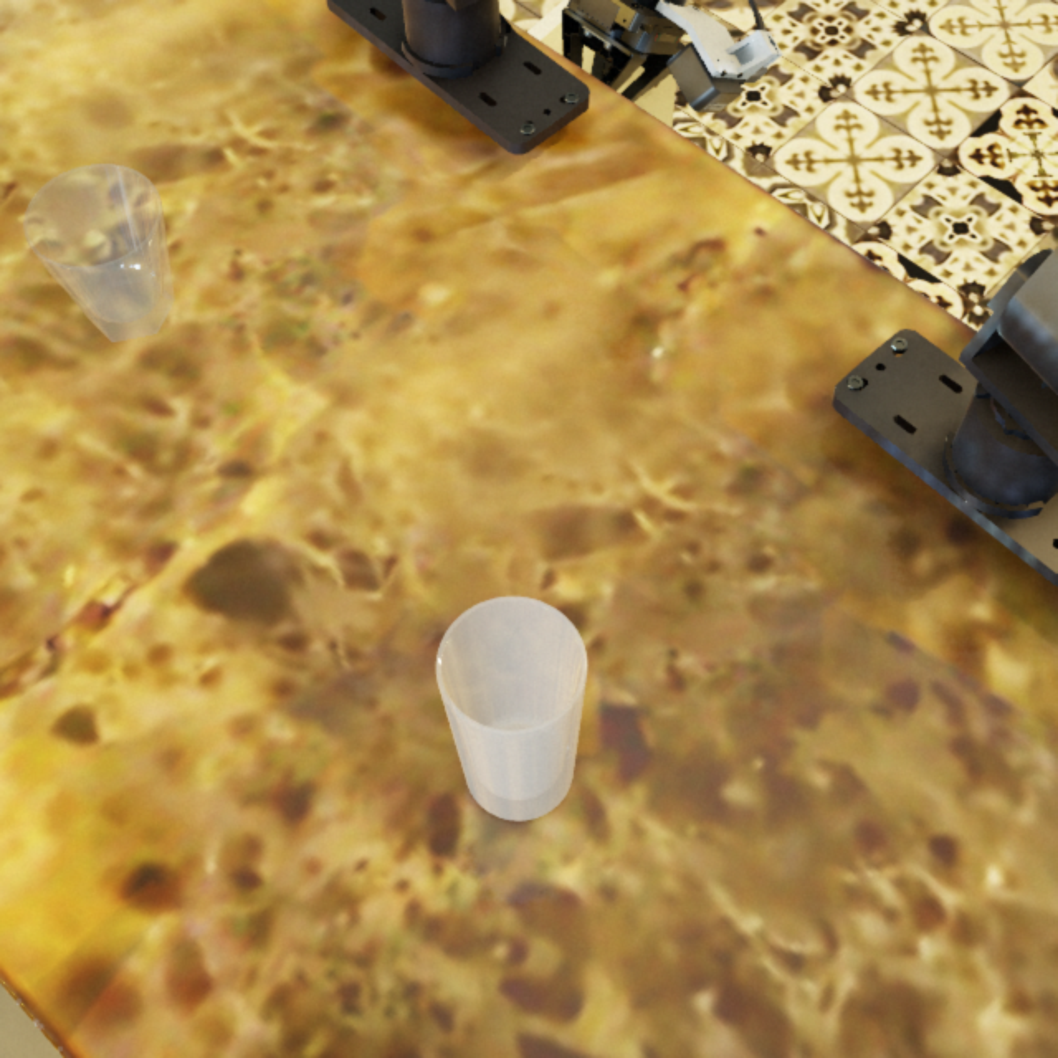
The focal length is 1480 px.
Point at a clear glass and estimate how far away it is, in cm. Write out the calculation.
Position in the image: (131, 290)
Edge pixels: (84, 165), (113, 341)
Span in the image = √((113 − 84)² + (341 − 165)²) = 178 px
True span ≈ 10.5 cm
Distance from the camera = focal length × true span ÷ span in the image = 1480 × 10.5 ÷ 178 = 87.3 cm
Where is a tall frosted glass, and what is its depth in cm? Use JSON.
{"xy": [511, 688], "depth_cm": 73.8}
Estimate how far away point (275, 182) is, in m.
0.968
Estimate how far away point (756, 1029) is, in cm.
70.3
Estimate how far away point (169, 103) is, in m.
1.005
